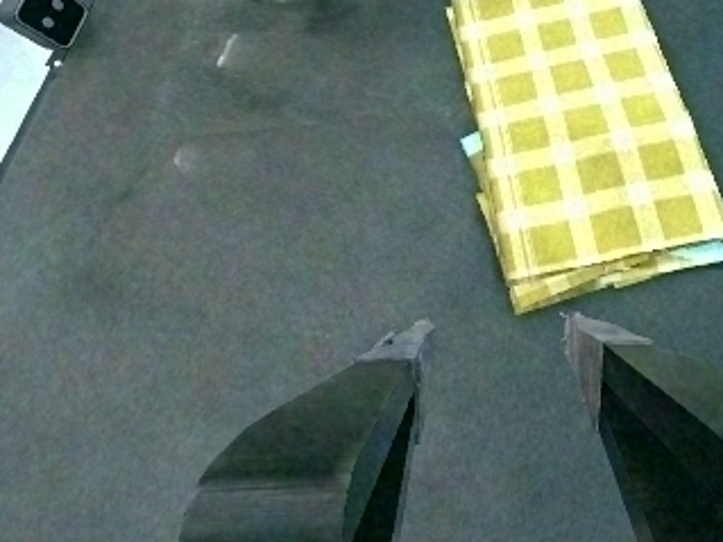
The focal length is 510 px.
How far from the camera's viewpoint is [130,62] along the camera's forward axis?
48.5 cm

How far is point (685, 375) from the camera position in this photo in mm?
86

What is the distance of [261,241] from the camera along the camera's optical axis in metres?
0.414

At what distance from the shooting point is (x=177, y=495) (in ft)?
1.314

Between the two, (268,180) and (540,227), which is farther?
(268,180)

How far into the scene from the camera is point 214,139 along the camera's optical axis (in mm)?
444

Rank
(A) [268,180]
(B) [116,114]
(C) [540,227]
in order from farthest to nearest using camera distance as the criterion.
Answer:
(B) [116,114]
(A) [268,180]
(C) [540,227]

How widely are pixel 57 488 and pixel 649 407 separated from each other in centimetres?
43.7

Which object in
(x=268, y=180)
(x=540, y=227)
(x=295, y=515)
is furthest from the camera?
(x=268, y=180)

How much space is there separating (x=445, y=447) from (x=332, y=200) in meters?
0.193

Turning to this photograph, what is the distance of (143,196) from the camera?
454 millimetres

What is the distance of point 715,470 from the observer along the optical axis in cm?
6.7

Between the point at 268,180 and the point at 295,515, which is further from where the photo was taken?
the point at 268,180

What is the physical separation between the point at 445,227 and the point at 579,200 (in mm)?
99

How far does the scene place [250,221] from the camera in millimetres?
420

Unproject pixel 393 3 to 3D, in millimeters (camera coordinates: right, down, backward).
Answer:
(29, -228, -415)

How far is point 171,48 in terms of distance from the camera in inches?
18.69

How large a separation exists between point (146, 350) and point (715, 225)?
0.405 metres

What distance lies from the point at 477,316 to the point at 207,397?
0.196 m

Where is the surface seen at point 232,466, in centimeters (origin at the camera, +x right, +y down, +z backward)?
(-1.5, 2.5, -7.8)

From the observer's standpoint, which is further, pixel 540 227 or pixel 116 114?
pixel 116 114

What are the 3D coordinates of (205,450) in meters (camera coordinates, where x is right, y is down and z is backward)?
(-0.095, 0.116, -0.400)

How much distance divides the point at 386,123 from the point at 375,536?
33.7 centimetres
